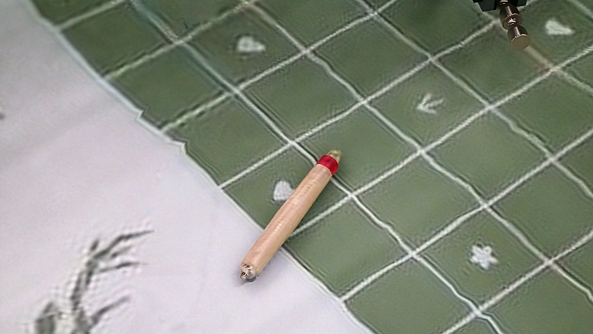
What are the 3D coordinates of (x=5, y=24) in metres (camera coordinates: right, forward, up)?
(-0.162, 1.021, 0.079)

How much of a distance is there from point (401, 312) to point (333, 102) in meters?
0.145

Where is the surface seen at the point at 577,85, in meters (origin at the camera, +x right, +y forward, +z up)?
(0.154, 1.000, 0.044)

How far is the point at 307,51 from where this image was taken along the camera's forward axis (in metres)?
1.015

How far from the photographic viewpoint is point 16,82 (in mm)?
991

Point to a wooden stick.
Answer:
(295, 211)

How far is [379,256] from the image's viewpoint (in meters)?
0.919

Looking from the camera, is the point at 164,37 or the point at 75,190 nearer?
the point at 75,190

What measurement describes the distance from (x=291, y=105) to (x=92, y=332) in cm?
18.1

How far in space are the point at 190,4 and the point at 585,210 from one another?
0.840ft

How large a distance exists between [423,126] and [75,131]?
18.5cm

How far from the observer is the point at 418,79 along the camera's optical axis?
1.003 m

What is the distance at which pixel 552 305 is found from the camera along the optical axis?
0.901 meters

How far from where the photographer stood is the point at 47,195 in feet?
3.078

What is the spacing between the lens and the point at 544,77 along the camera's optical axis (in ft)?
3.302

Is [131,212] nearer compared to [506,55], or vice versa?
[131,212]

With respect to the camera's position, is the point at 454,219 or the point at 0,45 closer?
the point at 454,219

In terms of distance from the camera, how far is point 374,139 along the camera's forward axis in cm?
97.2
